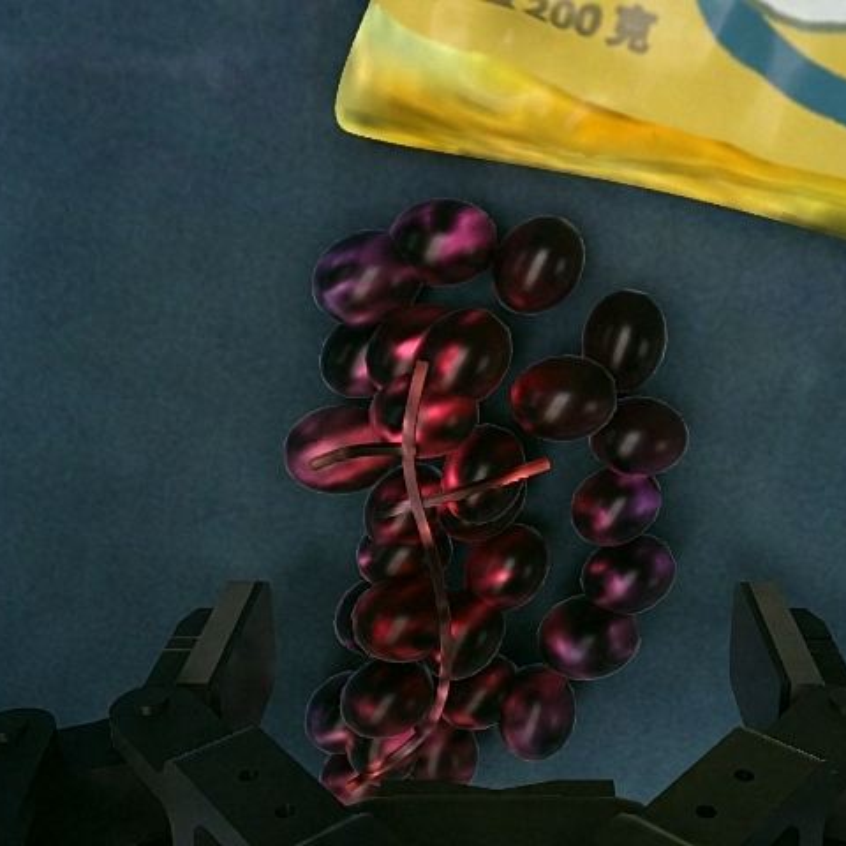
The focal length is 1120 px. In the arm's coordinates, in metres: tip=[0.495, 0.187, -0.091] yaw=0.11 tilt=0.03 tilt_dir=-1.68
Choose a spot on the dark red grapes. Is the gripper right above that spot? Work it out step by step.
Dark red grapes: at (393, 691)
Where the gripper would land: (503, 587)
Gap right in the picture ≈ -0.023 m
Gap up in the picture ≈ -0.026 m
Picture right, in the arm's axes = (cos(yaw), sin(yaw)) = (cos(0.11), sin(0.11)) = (0.994, 0.110)
Picture up, in the arm's axes = (-sin(yaw), cos(yaw)) = (-0.110, 0.994)
Move = gap right × picture right + gap up × picture up = -0.023 × (0.994, 0.110) + (-0.026) × (-0.110, 0.994) = (-0.020, -0.028) m
Target = tip + move = (0.495, 0.187) + (-0.020, -0.028) = (0.475, 0.159) m
Length of the move = √((-0.020)² + (-0.028)²) = 0.034 m
Lined up (within 0.02 m)? 0.034 ≥ 0.02, so no
